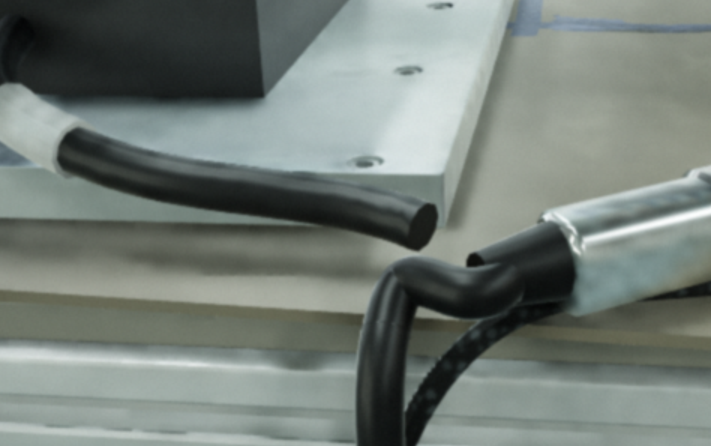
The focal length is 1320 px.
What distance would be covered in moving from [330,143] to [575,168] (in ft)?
0.223

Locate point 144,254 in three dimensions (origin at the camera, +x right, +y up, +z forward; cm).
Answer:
(-5.0, -0.7, 31.8)

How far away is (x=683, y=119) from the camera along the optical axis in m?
0.388

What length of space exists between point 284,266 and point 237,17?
8.7 cm

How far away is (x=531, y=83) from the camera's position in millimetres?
428

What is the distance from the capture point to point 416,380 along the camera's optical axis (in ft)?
0.952

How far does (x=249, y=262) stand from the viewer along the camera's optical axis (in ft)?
1.021

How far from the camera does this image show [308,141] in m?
0.341

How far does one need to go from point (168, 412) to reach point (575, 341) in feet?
0.324

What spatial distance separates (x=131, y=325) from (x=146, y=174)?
3.5cm

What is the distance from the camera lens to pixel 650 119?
1.278 ft

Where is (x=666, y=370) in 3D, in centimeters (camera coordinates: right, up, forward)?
(6.8, -3.2, 28.5)

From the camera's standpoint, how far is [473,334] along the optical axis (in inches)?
10.72

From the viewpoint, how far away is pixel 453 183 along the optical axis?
337 millimetres

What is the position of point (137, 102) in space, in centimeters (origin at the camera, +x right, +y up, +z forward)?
(-6.2, 3.4, 37.9)

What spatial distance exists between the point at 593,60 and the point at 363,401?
22.8cm

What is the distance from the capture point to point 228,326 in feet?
0.987
